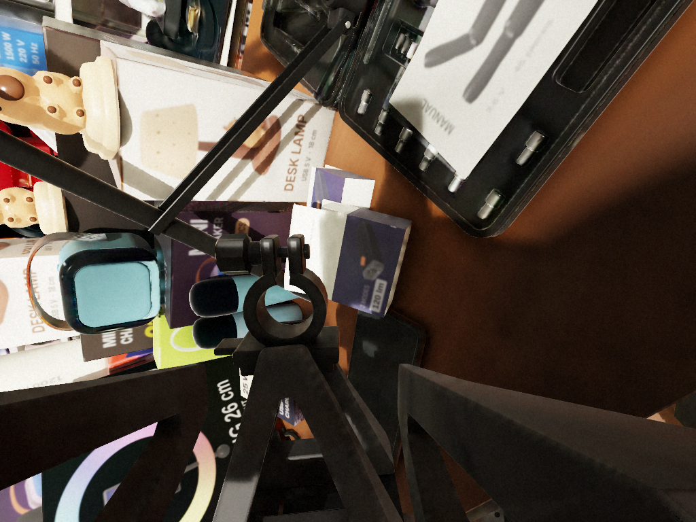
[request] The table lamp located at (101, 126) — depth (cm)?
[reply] 23.4
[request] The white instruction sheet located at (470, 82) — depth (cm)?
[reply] 20.5
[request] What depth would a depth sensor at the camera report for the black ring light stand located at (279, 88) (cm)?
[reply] 24.2
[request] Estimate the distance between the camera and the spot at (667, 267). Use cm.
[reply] 15.9
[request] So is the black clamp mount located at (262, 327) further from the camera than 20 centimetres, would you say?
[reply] nope
